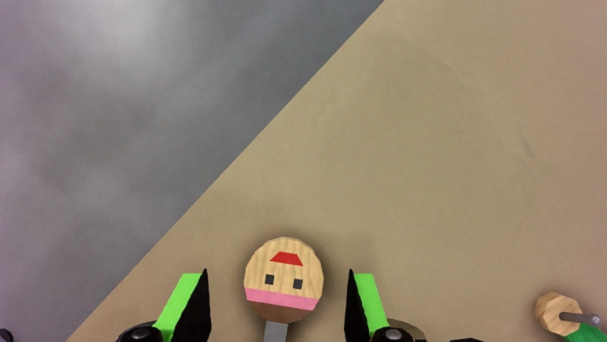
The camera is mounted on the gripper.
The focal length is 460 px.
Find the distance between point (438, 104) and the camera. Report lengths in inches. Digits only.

8.6

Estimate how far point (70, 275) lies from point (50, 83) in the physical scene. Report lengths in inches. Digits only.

18.7

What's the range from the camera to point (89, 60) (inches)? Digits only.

44.6

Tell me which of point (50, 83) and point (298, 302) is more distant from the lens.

point (50, 83)

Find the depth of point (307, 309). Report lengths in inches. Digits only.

8.2

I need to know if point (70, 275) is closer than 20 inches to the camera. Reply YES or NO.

NO.

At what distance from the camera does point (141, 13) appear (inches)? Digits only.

44.7

